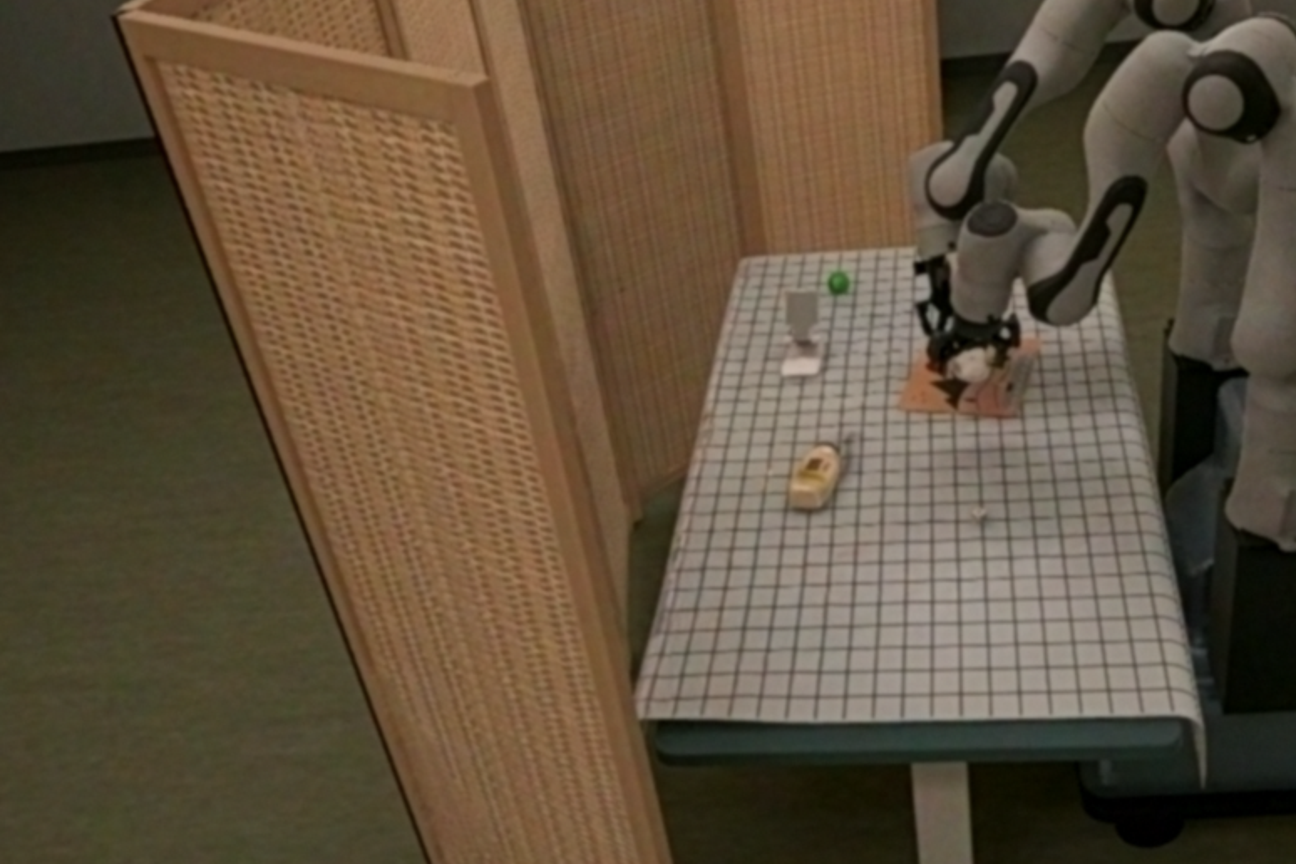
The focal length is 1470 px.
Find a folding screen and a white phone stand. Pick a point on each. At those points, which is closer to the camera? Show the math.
Folding screen: pixel (556, 149), depth ≈ 304.9 cm
White phone stand: pixel (807, 307), depth ≈ 264.1 cm
Depths: 264.1 < 304.9
Closer to the camera: white phone stand
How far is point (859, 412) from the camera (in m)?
2.507
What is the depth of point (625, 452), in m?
3.488
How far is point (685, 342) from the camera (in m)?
3.499
